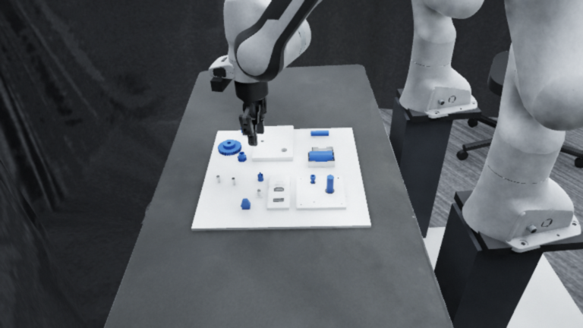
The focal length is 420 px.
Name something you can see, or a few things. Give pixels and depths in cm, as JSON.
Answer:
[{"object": "thick blue cylinder", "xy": [316, 156], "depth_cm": 104.5}, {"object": "large blue gear", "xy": [224, 146], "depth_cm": 111.3}]

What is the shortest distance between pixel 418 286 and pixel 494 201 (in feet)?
0.726

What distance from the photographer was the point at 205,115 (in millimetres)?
1296

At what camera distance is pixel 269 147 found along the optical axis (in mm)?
1109

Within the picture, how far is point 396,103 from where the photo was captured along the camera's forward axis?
1.328 m

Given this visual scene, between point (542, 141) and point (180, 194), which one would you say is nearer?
point (542, 141)

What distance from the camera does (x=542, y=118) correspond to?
2.029 feet

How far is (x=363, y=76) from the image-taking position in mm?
1470

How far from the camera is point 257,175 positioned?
1.014 m

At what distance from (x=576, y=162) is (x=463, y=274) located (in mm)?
1707

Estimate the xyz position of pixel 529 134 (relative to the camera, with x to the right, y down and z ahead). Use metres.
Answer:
(0.408, -0.050, 0.721)

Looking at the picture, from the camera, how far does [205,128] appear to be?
1.233m

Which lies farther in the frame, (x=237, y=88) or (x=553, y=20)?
(x=237, y=88)

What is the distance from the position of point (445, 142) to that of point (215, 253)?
80.8 centimetres

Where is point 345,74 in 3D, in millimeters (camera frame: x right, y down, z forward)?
(189, -314, 1484)

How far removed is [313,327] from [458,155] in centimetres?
180.0

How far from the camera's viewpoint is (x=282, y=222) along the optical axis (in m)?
0.907

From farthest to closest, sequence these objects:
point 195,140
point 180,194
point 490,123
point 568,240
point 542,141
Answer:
point 490,123, point 195,140, point 180,194, point 568,240, point 542,141
